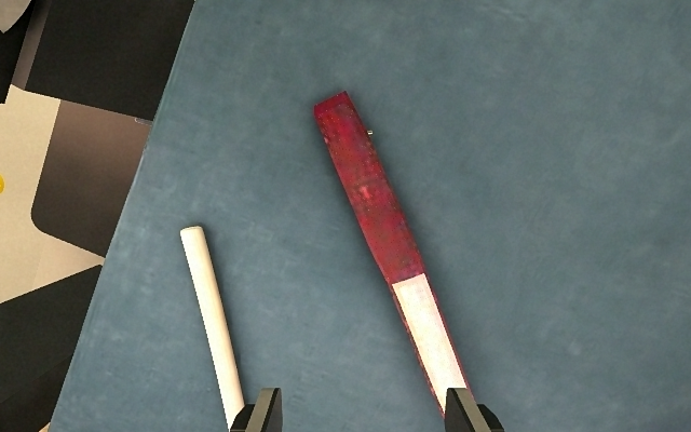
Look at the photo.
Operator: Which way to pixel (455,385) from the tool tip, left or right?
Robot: right
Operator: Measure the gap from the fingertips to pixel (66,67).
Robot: approximately 0.313 metres
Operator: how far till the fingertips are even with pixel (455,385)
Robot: approximately 0.084 metres
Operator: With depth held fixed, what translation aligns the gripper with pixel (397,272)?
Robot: right by 0.030 metres / up by 0.017 metres
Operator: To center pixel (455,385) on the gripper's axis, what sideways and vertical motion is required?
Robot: right by 0.072 metres / down by 0.064 metres
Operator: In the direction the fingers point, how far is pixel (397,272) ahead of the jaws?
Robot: approximately 0.098 metres
